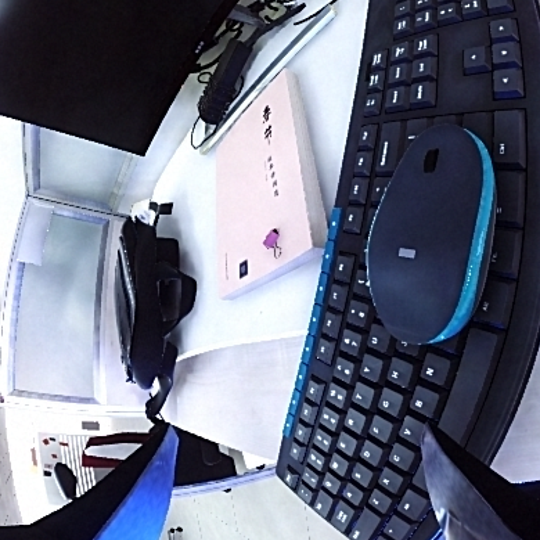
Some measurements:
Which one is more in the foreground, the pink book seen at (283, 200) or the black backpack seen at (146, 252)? The pink book
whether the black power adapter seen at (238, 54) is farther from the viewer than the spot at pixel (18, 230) No
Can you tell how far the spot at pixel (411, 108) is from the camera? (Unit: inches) Around 6.4 in
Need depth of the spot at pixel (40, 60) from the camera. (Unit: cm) Around 29.8 cm
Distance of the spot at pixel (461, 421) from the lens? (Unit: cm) Around 12.3 cm
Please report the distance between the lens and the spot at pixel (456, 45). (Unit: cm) Around 13.2 cm
